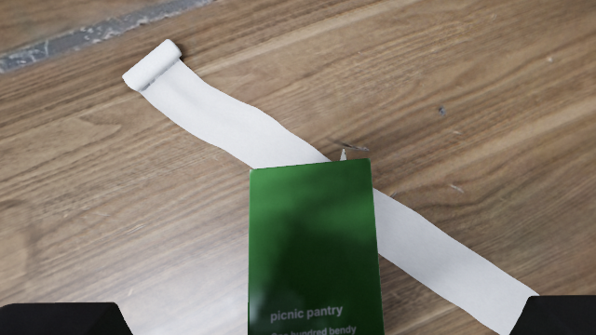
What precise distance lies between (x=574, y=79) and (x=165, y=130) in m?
0.40

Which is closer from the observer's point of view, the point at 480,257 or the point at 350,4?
the point at 480,257

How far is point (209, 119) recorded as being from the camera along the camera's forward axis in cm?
28.3

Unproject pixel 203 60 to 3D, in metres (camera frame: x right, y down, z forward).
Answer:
(-0.091, -0.104, 0.297)

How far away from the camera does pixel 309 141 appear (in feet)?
0.93

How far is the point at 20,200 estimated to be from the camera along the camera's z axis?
264 mm

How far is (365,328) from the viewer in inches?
4.85

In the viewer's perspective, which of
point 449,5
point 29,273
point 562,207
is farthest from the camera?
point 449,5

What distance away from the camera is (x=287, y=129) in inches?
11.24

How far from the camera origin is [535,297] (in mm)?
45

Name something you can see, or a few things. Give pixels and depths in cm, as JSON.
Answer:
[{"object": "green package", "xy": [336, 272], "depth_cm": 12.8}, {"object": "white strip", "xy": [151, 80], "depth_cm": 28.4}]

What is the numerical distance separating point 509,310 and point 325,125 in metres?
0.22

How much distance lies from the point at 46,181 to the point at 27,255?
2.45 inches

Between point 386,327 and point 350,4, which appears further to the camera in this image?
point 350,4

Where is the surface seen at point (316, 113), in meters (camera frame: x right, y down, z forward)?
(0.017, -0.051, 0.290)

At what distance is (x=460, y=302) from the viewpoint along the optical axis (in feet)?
0.85

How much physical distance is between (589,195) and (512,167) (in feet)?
0.24

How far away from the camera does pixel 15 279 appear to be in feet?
0.82
